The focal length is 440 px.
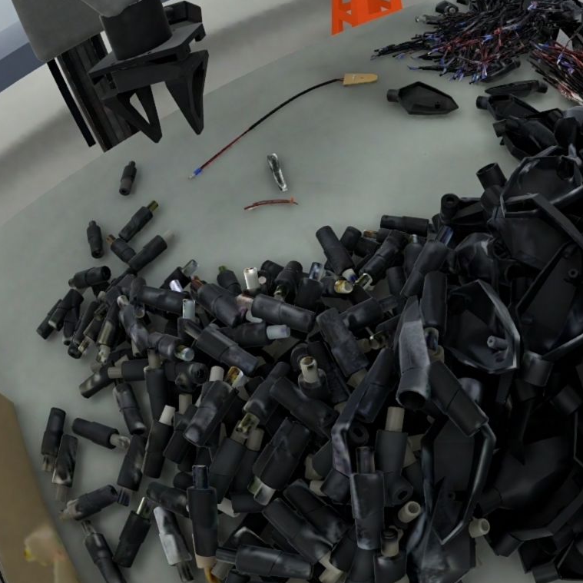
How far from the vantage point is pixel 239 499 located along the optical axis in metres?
0.258

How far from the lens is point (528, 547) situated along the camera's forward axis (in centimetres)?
21.5

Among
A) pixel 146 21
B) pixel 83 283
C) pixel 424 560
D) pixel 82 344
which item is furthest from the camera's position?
pixel 83 283

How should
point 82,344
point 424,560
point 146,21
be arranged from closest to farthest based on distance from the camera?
point 424,560
point 146,21
point 82,344

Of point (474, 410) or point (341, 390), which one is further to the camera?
point (341, 390)

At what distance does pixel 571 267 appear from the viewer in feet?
0.700

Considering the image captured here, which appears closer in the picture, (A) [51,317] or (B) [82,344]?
(B) [82,344]

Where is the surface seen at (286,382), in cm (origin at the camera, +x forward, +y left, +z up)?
(26.4, 0.4, -5.6)

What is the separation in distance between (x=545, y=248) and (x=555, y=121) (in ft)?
0.741

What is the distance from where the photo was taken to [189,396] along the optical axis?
303mm

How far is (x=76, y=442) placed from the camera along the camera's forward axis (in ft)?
1.076

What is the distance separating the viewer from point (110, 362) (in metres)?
0.352

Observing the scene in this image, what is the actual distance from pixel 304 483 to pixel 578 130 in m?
0.298

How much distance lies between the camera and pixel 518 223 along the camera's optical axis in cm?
24.3

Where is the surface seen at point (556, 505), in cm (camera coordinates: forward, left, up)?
(21.2, -15.5, -13.9)

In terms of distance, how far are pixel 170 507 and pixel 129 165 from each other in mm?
415

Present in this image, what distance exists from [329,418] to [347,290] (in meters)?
0.105

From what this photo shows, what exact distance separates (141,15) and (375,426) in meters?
0.357

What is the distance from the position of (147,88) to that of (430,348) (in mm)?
365

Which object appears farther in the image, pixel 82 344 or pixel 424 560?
pixel 82 344

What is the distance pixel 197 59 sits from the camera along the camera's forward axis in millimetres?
347

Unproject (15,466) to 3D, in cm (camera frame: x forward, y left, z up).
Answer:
(30.3, 23.9, -15.2)

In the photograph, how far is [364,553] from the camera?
0.685 feet
